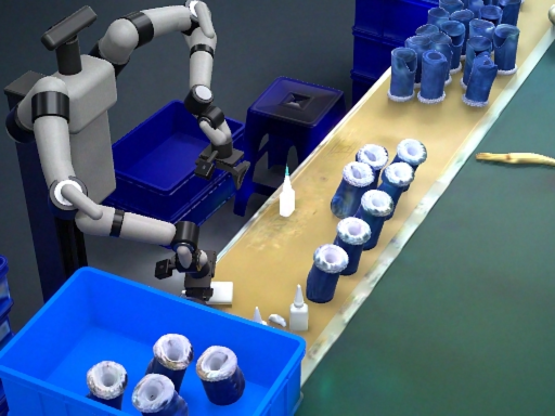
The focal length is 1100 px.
Estimate the real-world distance between the spot at x=151, y=354 and the spot at x=64, y=155. Use m.
0.52
Between the spot at x=508, y=319 and the spot at x=374, y=238, how far is it? Use m.
0.42
How far does the spot at x=374, y=238 lie from the point of view of this shot? Use m.
2.93
Quick one: the spot at x=64, y=155 nearer the lens than the spot at x=317, y=171? Answer yes or no.
yes
Tell me the distance from the viewpoint to the spot at x=151, y=354. Use m.
2.64
Distance of the spot at x=74, y=315 relative to the spot at x=447, y=388? Use m.
0.90
For this image, determine the depth of the spot at x=74, y=315. Use m.
2.63
